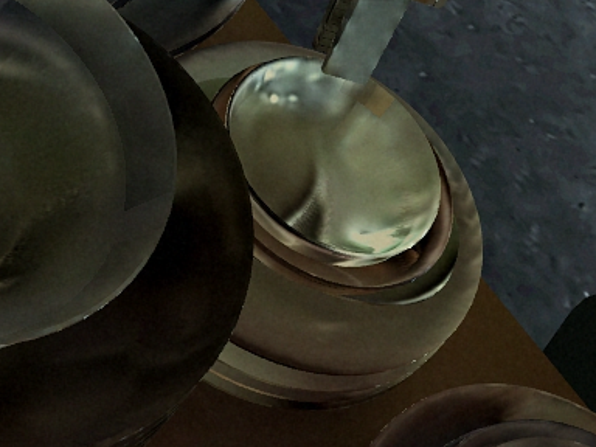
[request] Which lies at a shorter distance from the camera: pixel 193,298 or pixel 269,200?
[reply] Pixel 193,298
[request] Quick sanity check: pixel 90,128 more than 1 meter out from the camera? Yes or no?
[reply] No
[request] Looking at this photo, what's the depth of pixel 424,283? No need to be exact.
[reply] 0.60 meters
